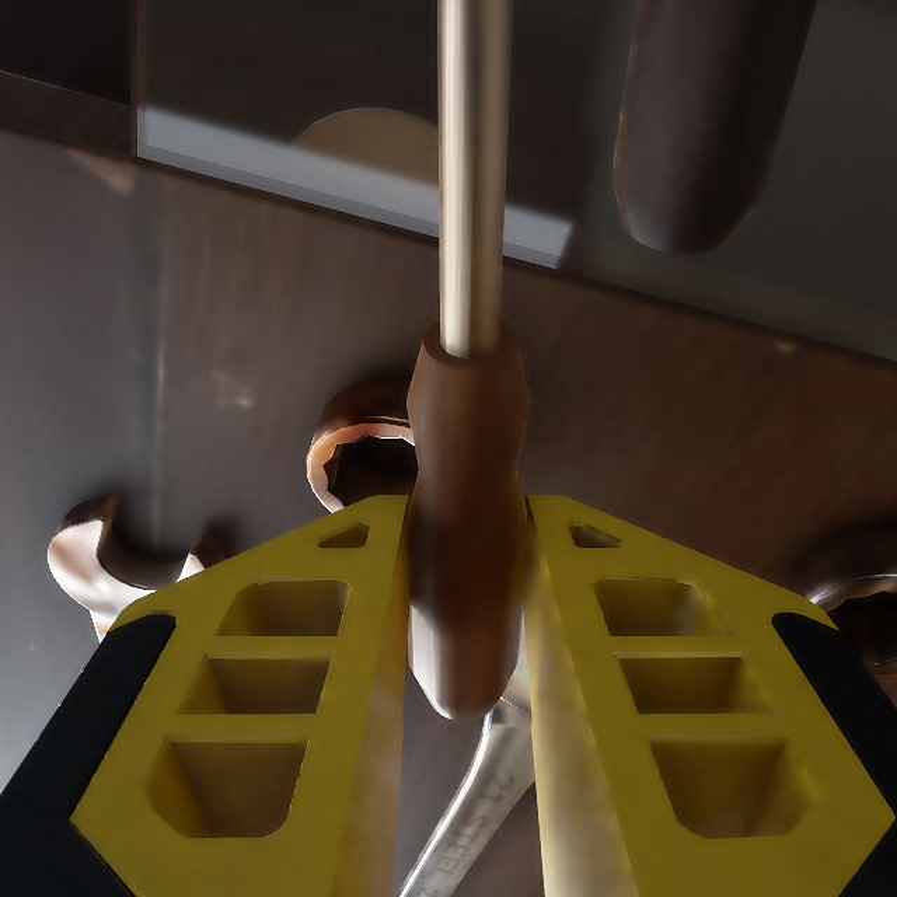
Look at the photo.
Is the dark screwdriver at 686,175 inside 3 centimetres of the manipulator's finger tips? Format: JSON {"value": false}
